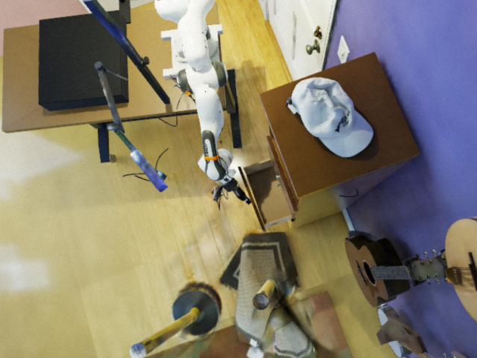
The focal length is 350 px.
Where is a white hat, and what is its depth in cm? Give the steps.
Pixel: (347, 136)
Opposite edges: (301, 81), (361, 150)
Size in the image = sqrt((361 - 301)^2 + (150 - 81)^2) = 91 px
Actual size ≈ 27.9 cm
Distance from the camera = focal length * actual size / size in the image = 350 * 27.9 / 91 = 107.3 cm
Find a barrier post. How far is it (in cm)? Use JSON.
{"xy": [198, 307], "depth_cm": 246.2}
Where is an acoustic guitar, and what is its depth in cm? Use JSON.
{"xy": [372, 261], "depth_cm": 153.4}
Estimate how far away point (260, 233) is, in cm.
252.4
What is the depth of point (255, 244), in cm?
251.3
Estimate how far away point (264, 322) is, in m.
2.418
